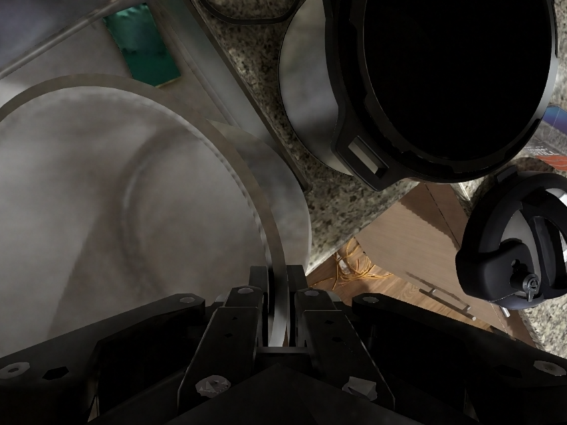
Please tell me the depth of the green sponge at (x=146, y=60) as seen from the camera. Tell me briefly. 51.8 centimetres, roughly.
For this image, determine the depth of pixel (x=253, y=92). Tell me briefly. About 44.5 centimetres.
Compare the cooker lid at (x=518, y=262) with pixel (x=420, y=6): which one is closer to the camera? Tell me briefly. Pixel (x=420, y=6) is closest.
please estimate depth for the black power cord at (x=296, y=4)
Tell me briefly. Roughly 40.8 centimetres.
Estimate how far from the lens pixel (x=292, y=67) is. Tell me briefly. The camera is 35.3 centimetres from pixel (x=292, y=67).
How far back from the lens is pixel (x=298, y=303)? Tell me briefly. It's 11.0 centimetres away.
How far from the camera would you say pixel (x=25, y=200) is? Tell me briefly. Pixel (x=25, y=200) sits about 21.7 centimetres away.
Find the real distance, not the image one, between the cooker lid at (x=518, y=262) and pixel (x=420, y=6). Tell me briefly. Close to 39.1 centimetres.
